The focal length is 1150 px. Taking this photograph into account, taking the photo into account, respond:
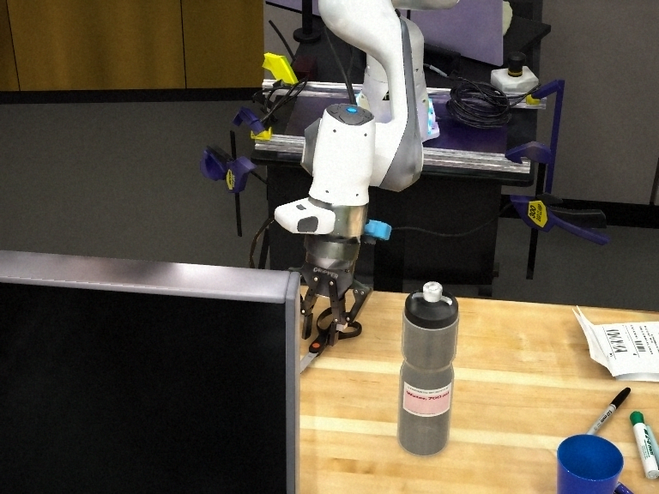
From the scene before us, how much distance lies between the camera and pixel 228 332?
69.7 cm

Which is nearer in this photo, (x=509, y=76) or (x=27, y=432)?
(x=27, y=432)

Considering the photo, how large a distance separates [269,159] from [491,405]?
2.863 ft

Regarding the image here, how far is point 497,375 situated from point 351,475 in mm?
300

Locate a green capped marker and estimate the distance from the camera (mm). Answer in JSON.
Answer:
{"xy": [649, 468], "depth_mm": 1528}

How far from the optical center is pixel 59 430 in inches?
29.93

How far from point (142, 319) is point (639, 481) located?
1.021 m

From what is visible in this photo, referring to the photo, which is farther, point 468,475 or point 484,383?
point 484,383

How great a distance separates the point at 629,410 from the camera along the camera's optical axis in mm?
1647

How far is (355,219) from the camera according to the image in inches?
65.05

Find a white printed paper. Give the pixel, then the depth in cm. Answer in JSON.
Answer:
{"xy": [635, 346], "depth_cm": 174.8}

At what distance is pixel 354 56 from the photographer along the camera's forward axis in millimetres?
2662

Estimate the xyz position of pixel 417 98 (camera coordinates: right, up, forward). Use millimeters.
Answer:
(174, 294, 2281)

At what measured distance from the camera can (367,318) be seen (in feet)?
5.971

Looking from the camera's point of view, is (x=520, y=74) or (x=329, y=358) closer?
(x=329, y=358)

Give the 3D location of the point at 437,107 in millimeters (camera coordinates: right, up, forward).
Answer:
(232, 301, 2492)

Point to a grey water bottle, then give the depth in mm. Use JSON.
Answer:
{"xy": [428, 347], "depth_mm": 1452}

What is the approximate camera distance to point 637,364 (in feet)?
5.594

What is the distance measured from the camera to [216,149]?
96.60 inches

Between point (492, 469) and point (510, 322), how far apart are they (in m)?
0.325
